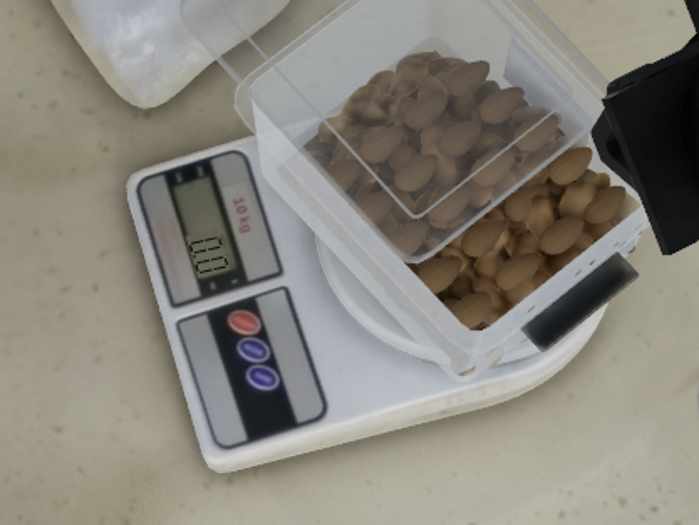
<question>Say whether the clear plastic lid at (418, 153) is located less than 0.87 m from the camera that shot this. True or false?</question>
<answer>false</answer>
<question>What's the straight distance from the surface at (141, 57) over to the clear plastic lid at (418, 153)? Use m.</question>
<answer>0.19 m</answer>
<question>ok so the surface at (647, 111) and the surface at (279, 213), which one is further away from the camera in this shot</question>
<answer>the surface at (279, 213)</answer>
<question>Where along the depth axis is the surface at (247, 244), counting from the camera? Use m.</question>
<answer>1.78 m</answer>
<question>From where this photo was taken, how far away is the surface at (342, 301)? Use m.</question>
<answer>1.76 m</answer>
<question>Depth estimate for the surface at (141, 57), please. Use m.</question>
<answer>1.81 m</answer>
